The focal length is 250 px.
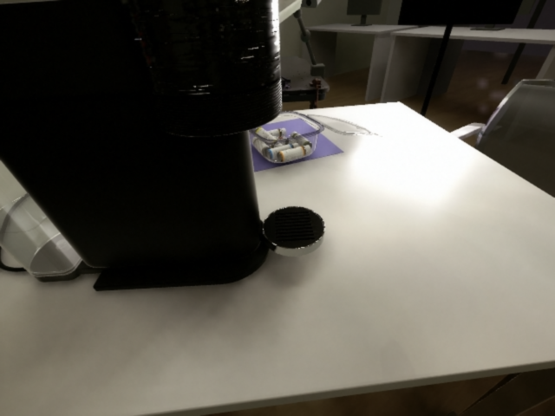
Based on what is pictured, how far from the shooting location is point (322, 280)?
33.4 centimetres

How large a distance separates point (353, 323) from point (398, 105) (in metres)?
0.81

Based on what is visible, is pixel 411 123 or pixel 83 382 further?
pixel 411 123

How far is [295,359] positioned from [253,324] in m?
0.06

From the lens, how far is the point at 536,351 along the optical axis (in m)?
0.26

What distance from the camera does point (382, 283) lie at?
0.33 m

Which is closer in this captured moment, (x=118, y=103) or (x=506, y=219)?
(x=118, y=103)

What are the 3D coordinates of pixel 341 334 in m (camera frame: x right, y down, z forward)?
(0.070, 0.138, 0.279)

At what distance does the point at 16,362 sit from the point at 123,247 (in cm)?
15.1

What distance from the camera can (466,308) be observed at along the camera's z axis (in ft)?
0.96

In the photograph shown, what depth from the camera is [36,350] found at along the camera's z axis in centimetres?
28.1

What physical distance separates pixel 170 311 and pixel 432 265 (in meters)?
0.34

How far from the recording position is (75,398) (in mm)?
244

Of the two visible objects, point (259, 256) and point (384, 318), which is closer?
point (384, 318)

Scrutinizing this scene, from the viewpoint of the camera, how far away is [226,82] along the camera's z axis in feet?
0.63

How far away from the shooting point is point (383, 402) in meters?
0.82

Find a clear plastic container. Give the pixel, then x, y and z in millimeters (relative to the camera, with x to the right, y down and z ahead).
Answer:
[300, 144], at (50, -140, 557)

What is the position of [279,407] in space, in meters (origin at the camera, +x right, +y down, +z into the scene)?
(0.007, 0.649, 0.827)
